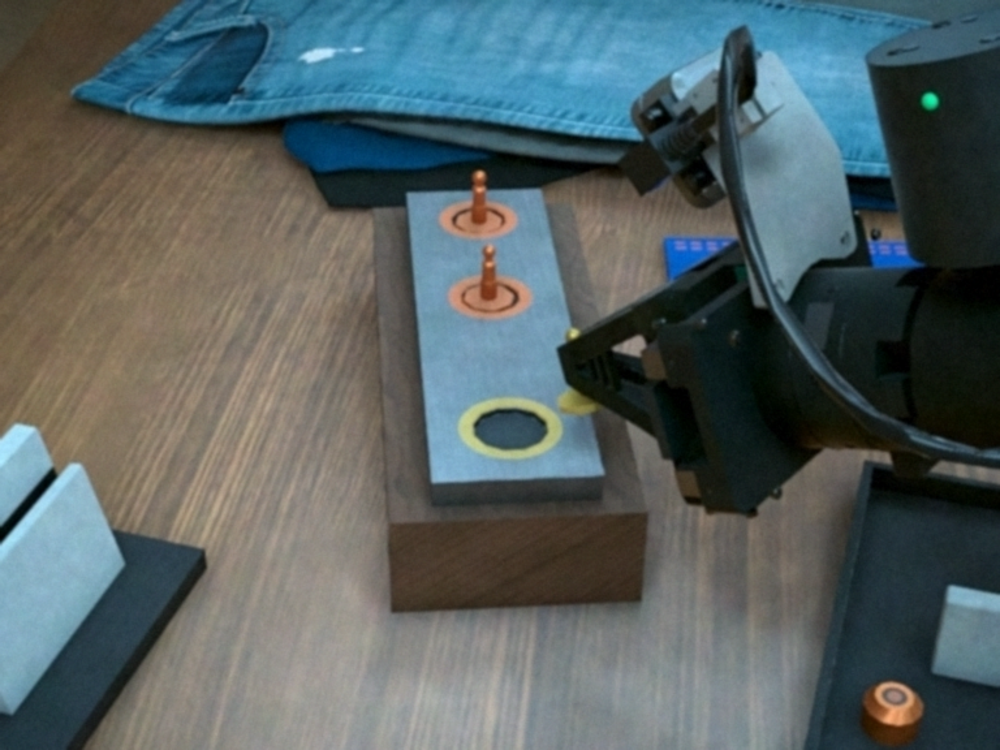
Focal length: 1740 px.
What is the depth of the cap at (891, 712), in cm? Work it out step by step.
True size ≈ 2.1 cm
Endpoints: (885, 744), (897, 683)
Size in pixels = sqrt((897 - 885)^2 + (744 - 683)^2) = 62 px
Distance from the camera = focal length * true size / size in pixels = 1740 * 2.1 / 62 = 58.9 cm
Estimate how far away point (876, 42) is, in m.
1.028
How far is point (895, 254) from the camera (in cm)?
88.2
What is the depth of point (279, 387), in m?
0.784
